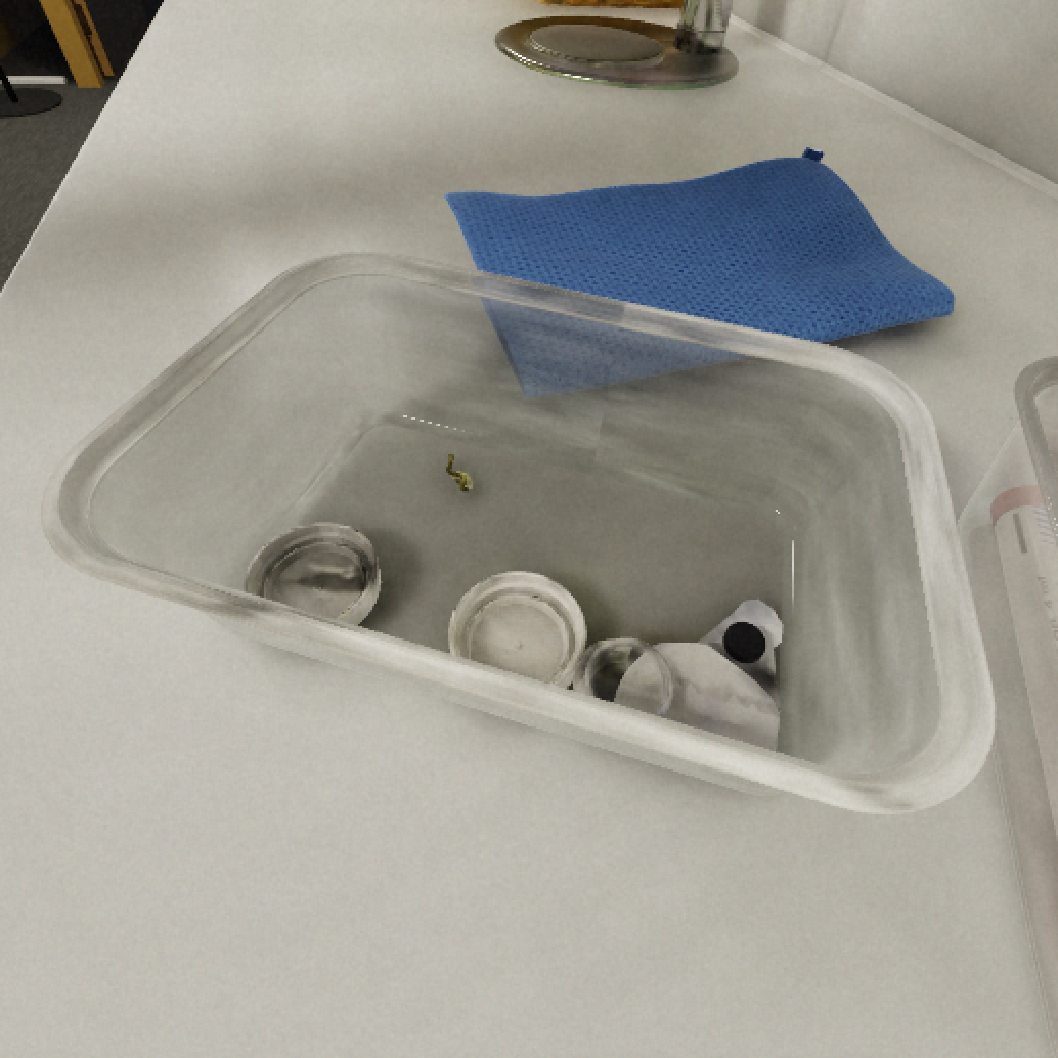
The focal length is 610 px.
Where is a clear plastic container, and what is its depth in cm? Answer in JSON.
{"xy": [631, 494], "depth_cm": 19.0}
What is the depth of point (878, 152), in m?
0.423
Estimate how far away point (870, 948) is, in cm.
11.8
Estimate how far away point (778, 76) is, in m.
0.536
